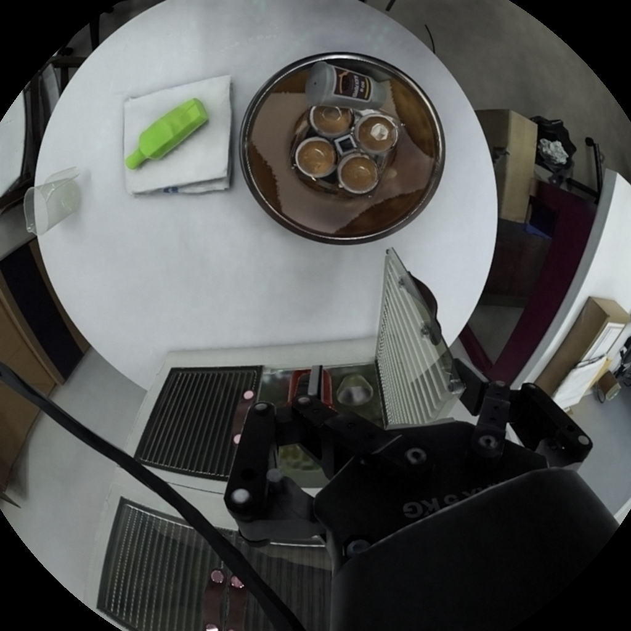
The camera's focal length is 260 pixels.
> If I'm looking through this camera, how far away is the spot at (341, 240)? No need to be exact.
25 centimeters.
> Taking depth into account, what's the distance between the toy pepper shaker at (344, 85) and the clear measuring cup at (54, 194)? No need to be exact.
42 centimeters.
> Looking at this photo, is the clear measuring cup at (54, 194) farther from the camera than the toy pepper shaker at (344, 85)? Reply YES or NO.
YES.
> How much distance separates the camera from the spot at (457, 218)? No need to be exact.
30 centimeters.
> How far is the spot at (329, 191) from me, looking through this camera? No need to be exact.
29 centimeters.
> depth of the spot at (180, 120)
No need to be exact.
19 centimeters.
